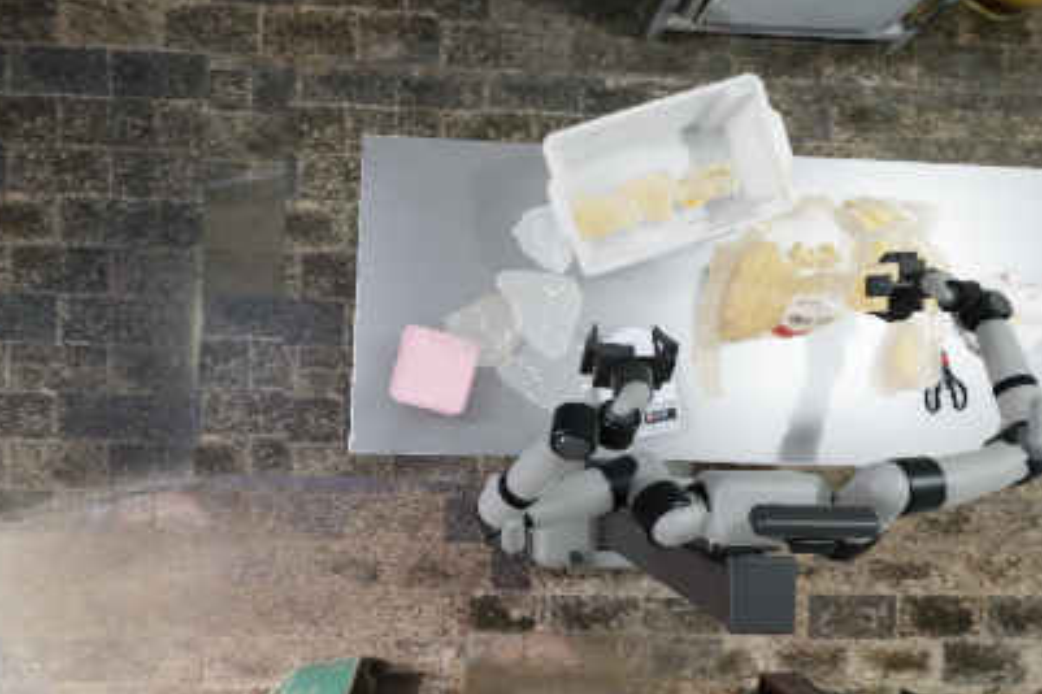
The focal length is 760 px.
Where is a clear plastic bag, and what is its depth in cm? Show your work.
Pixel: (541, 297)
Edges: (539, 272), (539, 350)
Span in pixels = 350 - 272 = 78 px
Actual span ≈ 15.5 cm
Distance = focal length × actual span / span in pixels = 760 × 15.5 / 78 = 151.0 cm
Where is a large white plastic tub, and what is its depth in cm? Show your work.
Pixel: (749, 141)
Edges: (553, 210), (786, 137)
Span in pixels = √((786 - 553)² + (210 - 137)²) = 244 px
Actual span ≈ 46.6 cm
Distance = focal length × actual span / span in pixels = 760 × 46.6 / 244 = 145.1 cm
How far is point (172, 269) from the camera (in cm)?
237.1
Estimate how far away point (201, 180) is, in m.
2.370
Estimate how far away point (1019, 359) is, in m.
1.264
